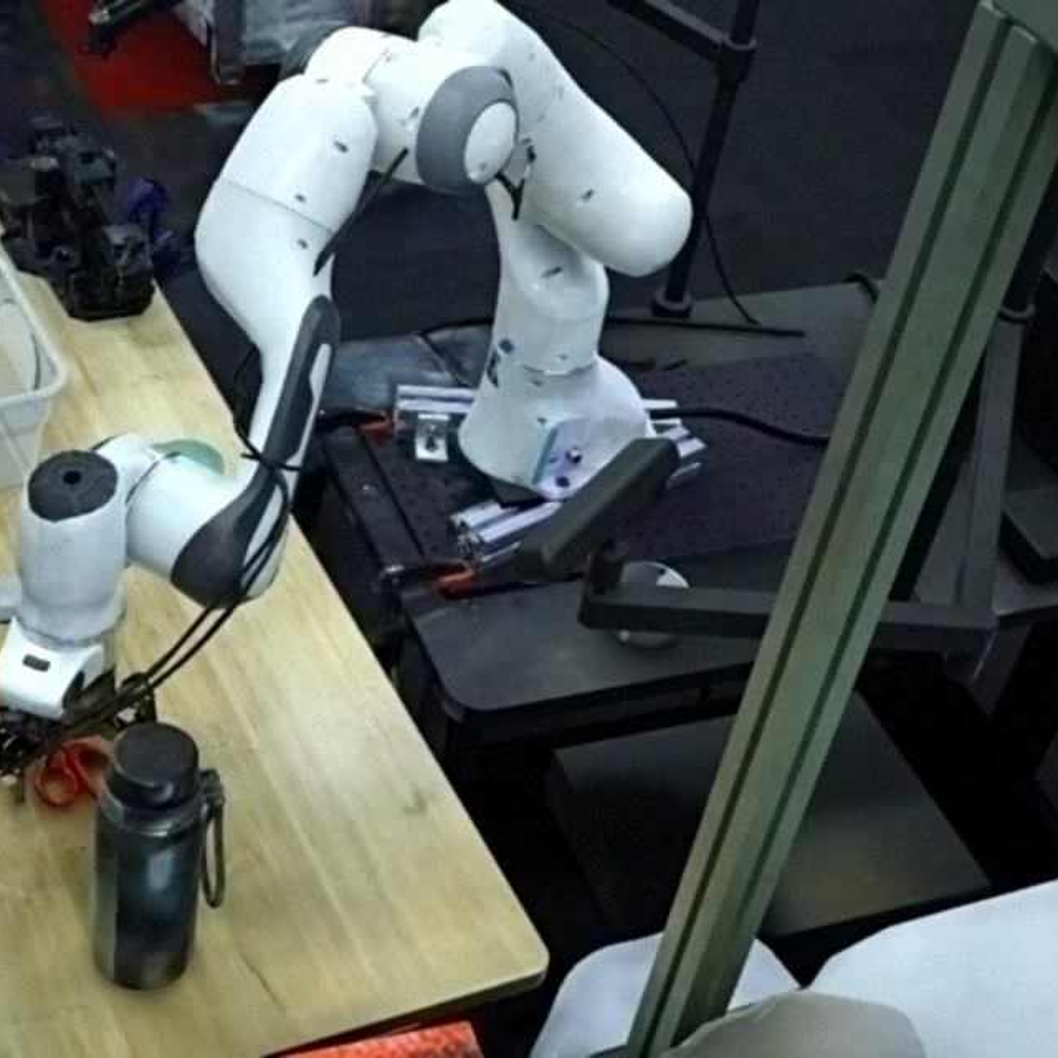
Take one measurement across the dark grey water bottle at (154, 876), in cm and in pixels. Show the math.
Actual size ≈ 10.0 cm
Opposite edges: (94, 875), (224, 879)
Apparent size = √((224 − 94)² + (879 − 875)²) = 130 px
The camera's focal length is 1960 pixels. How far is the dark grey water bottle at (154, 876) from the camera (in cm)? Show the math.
Distance = focal length × actual size / apparent size = 1960 × 10.0 / 130 = 150.8 cm
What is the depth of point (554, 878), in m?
2.591
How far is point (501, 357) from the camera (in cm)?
201.9
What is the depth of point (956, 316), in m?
1.080
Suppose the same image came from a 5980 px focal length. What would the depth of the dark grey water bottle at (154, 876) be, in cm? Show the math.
Distance = focal length × actual size / apparent size = 5980 × 10.0 / 130 = 460.0 cm
